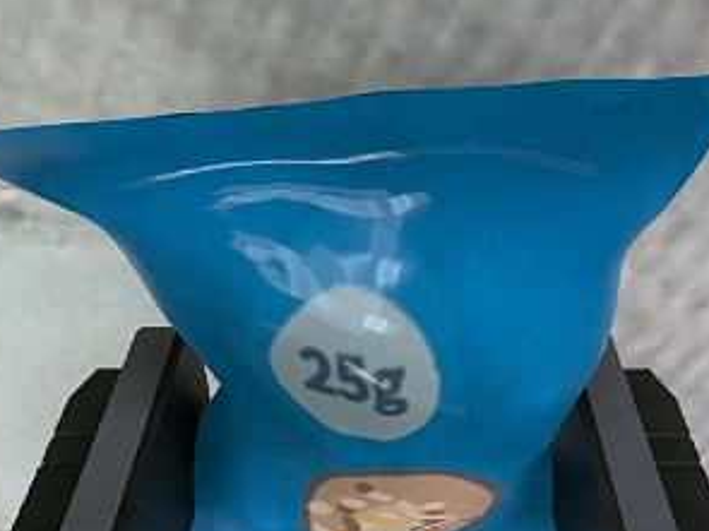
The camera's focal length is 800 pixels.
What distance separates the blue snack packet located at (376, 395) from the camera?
The depth of the blue snack packet located at (376, 395) is 7.7 cm.
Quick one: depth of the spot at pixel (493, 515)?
Relative to the camera, the spot at pixel (493, 515) sits at a depth of 9.9 cm.
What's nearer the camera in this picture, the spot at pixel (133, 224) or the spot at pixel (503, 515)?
Weighing the spot at pixel (133, 224) against the spot at pixel (503, 515) for camera distance, the nearer is the spot at pixel (133, 224).
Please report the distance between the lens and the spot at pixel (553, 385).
The distance between the camera and the spot at pixel (553, 385) comes out to 8.1 cm.
